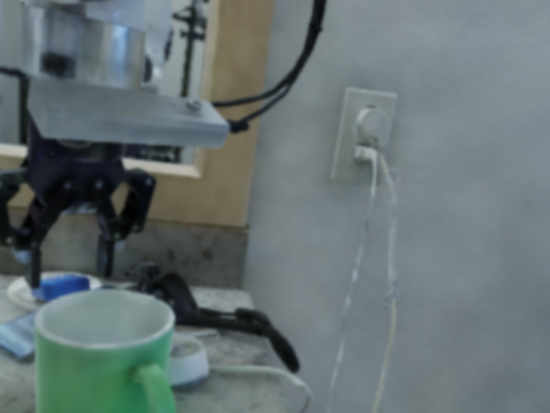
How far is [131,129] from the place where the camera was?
0.29 m

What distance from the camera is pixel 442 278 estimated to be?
0.63m

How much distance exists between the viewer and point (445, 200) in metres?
0.60

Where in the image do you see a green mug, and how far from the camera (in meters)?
[128, 394], 0.231 meters

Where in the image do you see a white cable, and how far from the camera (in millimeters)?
(362, 153), 531 millimeters

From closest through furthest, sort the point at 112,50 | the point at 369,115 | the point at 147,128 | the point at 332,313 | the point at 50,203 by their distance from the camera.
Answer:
1. the point at 147,128
2. the point at 112,50
3. the point at 50,203
4. the point at 369,115
5. the point at 332,313

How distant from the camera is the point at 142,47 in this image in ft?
1.15

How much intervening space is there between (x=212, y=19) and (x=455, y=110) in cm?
31.9

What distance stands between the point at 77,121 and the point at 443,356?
1.972ft

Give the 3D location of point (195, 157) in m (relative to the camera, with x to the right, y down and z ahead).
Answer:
(-0.093, -0.056, 0.518)

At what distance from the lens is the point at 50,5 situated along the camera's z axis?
301 mm

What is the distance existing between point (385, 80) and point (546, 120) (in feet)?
0.78

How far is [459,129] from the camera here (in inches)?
23.04

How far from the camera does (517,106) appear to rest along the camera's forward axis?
23.38 inches

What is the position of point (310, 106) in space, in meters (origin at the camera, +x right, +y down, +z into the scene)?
(0.041, -0.119, 0.542)

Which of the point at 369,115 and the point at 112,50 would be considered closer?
the point at 112,50

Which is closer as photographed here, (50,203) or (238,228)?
(50,203)

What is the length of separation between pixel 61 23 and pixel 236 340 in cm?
29.8

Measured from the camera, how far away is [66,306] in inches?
10.58
